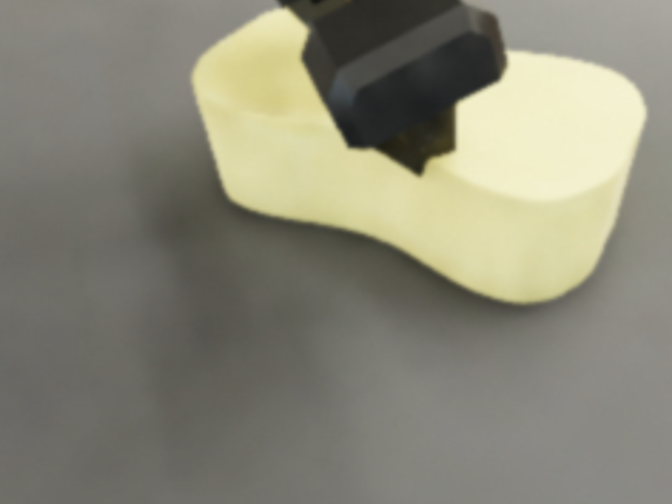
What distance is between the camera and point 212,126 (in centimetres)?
33.5

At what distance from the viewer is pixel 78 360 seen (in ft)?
0.98

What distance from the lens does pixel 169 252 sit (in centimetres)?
34.5

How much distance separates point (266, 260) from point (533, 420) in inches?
6.26

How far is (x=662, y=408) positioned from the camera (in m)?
0.24

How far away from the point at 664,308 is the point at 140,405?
0.796 ft

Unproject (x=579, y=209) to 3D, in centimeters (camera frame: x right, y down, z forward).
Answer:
(10.5, -1.8, 25.3)

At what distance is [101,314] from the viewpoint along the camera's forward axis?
31.9cm

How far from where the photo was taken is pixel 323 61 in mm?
210

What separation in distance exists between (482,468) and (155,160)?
27.2 centimetres

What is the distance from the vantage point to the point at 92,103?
0.46 meters

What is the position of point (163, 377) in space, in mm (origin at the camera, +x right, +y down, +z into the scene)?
(-71, 56, 287)

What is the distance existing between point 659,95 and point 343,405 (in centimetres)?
31.8

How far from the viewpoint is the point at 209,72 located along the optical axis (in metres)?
0.34

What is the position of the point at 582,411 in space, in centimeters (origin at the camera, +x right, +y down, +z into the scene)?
(10.5, 6.8, 24.4)

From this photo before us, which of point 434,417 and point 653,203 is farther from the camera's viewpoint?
point 653,203

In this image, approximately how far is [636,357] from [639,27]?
337 millimetres

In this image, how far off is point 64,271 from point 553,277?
0.793 feet

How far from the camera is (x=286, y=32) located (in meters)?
0.37
